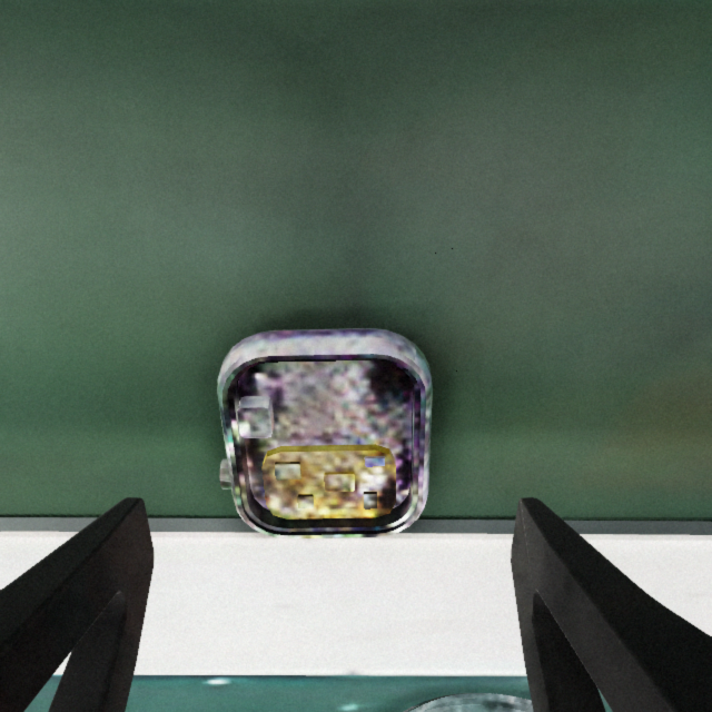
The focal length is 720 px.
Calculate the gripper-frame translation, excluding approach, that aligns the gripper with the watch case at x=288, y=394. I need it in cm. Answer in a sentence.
Aiming the tool tip at the watch case without moving forward requires 0.9 cm to the left and 1.1 cm up.
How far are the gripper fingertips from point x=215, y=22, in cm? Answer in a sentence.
Right now, point x=215, y=22 is 8.1 cm from the gripper tips.
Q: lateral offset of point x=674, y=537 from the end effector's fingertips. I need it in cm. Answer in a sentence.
To be in line with point x=674, y=537, the fingertips should slide 7.3 cm to the right.
